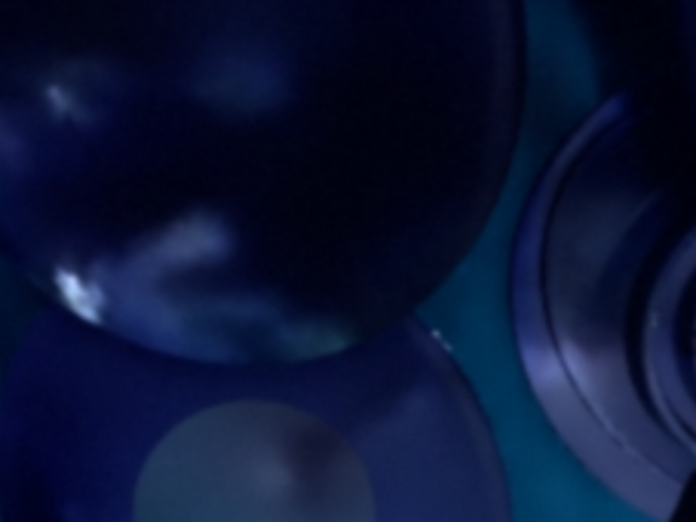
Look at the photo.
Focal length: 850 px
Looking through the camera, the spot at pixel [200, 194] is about 0.10 m away.
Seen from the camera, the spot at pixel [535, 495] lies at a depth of 0.13 m.
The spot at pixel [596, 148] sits 0.12 m from the camera.
